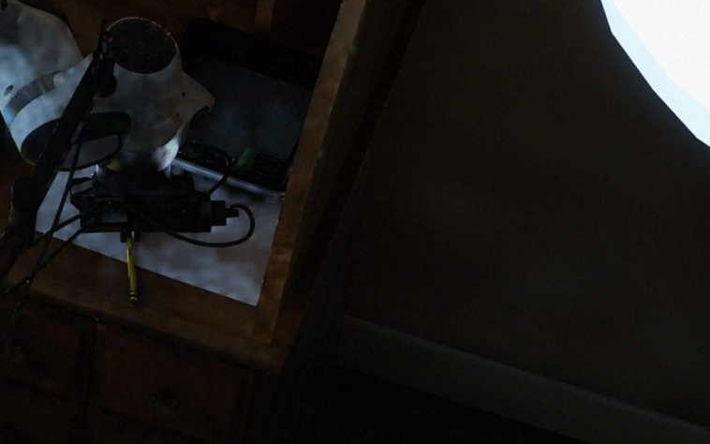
Query: Pixel [611, 91] or pixel [140, 185], farther from camera?
Result: That would be pixel [611, 91].
Query: Tell me whether pixel [455, 286] is closer to the camera than pixel [179, 83]. Yes or no?
Result: No.
Query: Estimate the true distance between pixel [0, 407] and pixel [455, 286]. Round it.
Result: They're about 0.8 meters apart.
Query: Am I right that pixel [0, 407] is closer to the camera than pixel [530, 334], or not? Yes or no?
Result: Yes.
